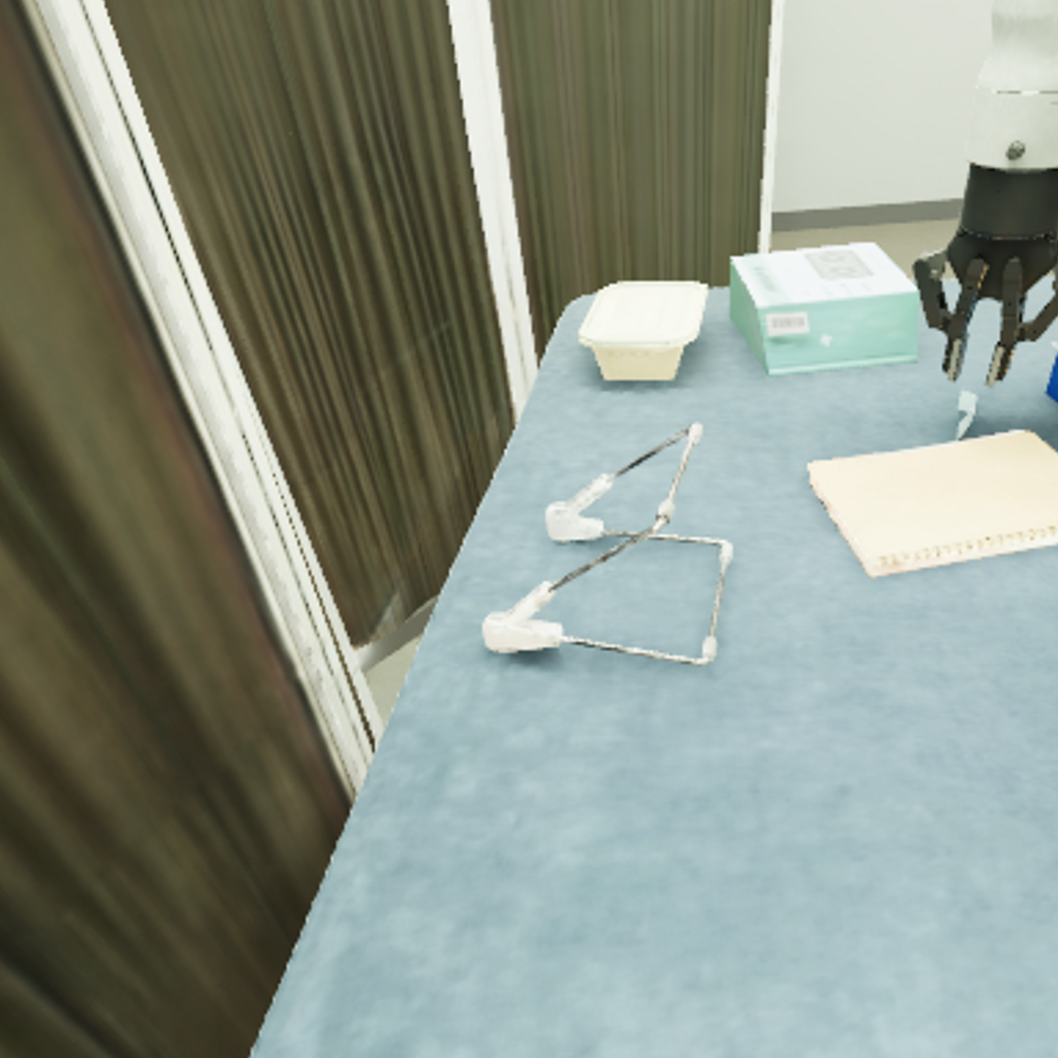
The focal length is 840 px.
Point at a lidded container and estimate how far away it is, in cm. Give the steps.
Position in the image: (651, 307)
Edges: (586, 314), (701, 314)
Span in the image = 701 - 586 = 115 px
Real span ~ 13.0 cm
Depth = focal length * real span / span in the image = 840 * 13.0 / 115 = 95.0 cm
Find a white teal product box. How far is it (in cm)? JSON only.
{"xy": [847, 332], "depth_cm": 88.0}
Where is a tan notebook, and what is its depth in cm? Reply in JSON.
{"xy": [1048, 502], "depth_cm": 65.9}
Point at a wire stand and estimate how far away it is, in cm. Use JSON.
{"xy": [511, 637], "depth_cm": 58.3}
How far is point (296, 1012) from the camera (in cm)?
40.6
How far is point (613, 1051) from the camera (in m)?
0.379
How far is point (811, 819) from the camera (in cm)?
46.5
